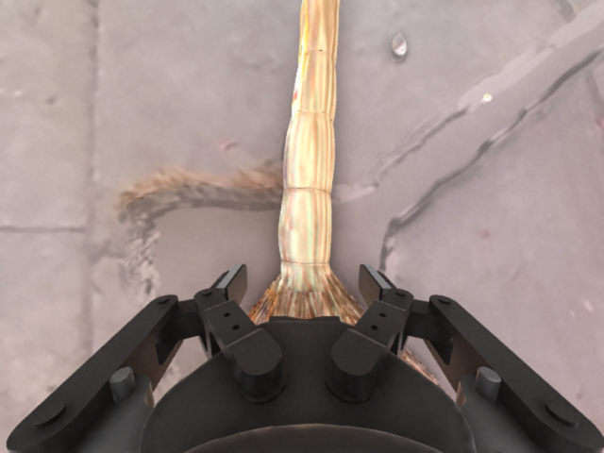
> quick check: the point at (282, 31) left or right of the tool tip
[1] right
[2] left
[2] left
> quick check: the point at (593, 32) left or right of the tool tip
[1] left
[2] right
[2] right
> quick check: the point at (381, 190) left or right of the tool tip
[1] right
[2] left
[1] right
> Tell the distance of the fingers tips to the straw broom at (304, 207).
[1] 0.11 m
[2] 0.05 m
[2] 0.05 m
> how far forward along the gripper's axis is the point at (381, 190) relative to the finger tips
[1] 0.11 m
[2] 0.19 m
[3] 0.06 m
[4] 0.34 m
[3] 0.06 m
